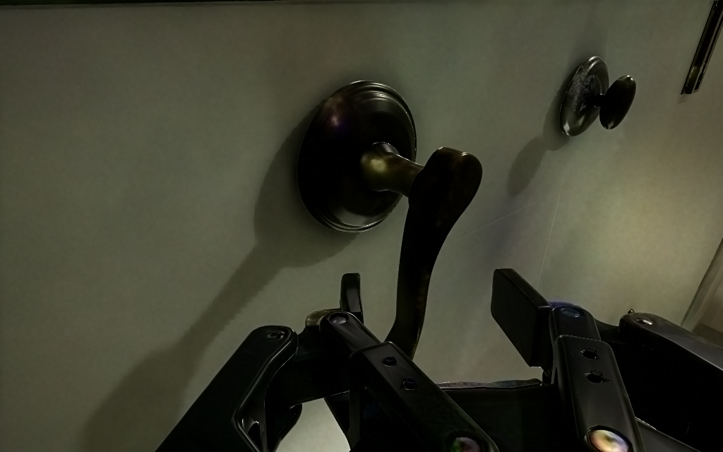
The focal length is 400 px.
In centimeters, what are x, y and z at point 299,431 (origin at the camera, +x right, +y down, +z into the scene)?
(-3.6, 12.1, 23.7)

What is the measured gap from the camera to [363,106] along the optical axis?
0.530ft

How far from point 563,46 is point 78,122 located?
262 millimetres

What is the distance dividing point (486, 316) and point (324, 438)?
0.530 feet

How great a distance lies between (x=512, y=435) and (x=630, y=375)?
0.193ft

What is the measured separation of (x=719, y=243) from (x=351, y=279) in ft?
4.010

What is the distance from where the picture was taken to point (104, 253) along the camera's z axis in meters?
0.134

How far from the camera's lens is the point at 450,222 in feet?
0.479

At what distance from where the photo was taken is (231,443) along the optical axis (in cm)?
7.6

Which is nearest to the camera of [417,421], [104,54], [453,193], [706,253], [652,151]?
[417,421]

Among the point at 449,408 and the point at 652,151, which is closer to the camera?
the point at 449,408

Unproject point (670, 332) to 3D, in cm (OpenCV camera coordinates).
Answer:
(8.4, 2.9, 10.9)

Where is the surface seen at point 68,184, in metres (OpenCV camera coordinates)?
(-0.088, -0.012, 0.121)

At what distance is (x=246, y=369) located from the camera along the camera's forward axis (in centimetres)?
9.8

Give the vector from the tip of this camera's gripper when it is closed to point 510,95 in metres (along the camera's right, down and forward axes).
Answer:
(0.061, -0.104, 0.068)

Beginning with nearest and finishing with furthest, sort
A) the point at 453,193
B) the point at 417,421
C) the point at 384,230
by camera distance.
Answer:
the point at 417,421, the point at 453,193, the point at 384,230

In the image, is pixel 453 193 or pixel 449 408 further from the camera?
pixel 453 193

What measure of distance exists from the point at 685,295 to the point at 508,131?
102.6 cm

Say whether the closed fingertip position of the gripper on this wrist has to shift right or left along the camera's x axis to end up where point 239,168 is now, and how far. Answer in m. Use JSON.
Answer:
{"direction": "left", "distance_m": 0.074}

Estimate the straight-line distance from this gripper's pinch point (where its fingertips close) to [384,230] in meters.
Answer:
0.053

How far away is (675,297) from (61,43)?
1.126 metres

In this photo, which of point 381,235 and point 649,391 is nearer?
point 649,391

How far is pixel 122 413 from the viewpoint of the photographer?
0.161 m

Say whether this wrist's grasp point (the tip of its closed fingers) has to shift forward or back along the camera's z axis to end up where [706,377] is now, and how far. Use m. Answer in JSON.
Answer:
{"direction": "back", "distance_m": 0.074}

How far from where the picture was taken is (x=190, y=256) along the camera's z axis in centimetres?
15.3

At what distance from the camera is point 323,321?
0.118 meters

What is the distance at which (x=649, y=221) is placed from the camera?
529 mm
